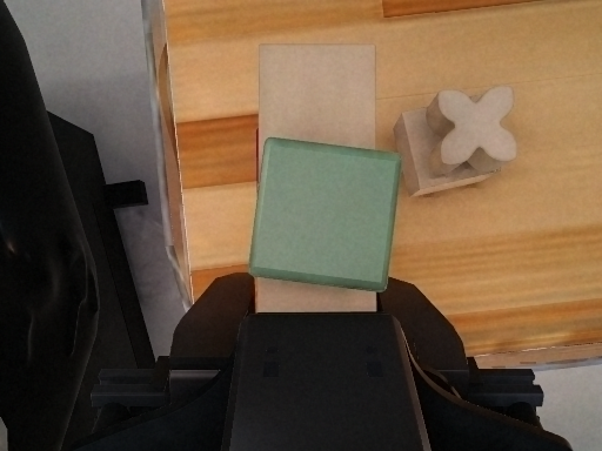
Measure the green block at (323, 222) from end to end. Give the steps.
Real size ~ 2.9 cm
Edges: (316, 284), (334, 144)
Size in the image = sqrt((334 - 316)**2 + (284 - 144)**2) = 141 px
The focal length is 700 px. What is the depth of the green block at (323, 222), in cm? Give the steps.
Depth = focal length * real size / size in the image = 700 * 2.9 / 141 = 14.4 cm
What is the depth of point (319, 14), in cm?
28.2
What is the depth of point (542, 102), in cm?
27.8
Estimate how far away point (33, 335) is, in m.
0.418
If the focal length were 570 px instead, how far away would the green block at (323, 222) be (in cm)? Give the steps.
Depth = focal length * real size / size in the image = 570 * 2.9 / 141 = 11.7 cm
